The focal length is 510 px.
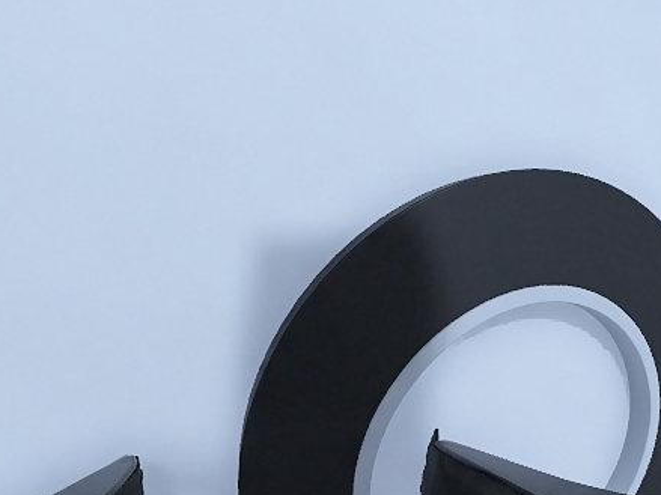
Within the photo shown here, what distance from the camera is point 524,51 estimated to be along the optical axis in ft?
0.327

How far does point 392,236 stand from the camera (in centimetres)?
8.8

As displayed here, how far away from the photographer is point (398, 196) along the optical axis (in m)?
0.097

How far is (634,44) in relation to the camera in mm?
104

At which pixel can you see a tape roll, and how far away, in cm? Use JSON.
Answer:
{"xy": [518, 220], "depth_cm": 9.2}

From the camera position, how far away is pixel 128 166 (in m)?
0.088

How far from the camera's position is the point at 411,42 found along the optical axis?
0.314 ft

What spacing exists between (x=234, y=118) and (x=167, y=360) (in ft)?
0.157

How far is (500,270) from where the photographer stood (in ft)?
0.302

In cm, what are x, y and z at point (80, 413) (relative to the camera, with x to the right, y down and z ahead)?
(-5.0, 3.3, 8.9)

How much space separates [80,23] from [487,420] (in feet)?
0.387

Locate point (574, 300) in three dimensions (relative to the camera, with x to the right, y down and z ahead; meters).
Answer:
(0.050, 0.010, 0.095)

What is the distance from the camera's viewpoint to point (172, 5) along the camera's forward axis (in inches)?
3.46

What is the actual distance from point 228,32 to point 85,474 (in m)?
0.095

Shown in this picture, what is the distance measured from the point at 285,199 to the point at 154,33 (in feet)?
0.135
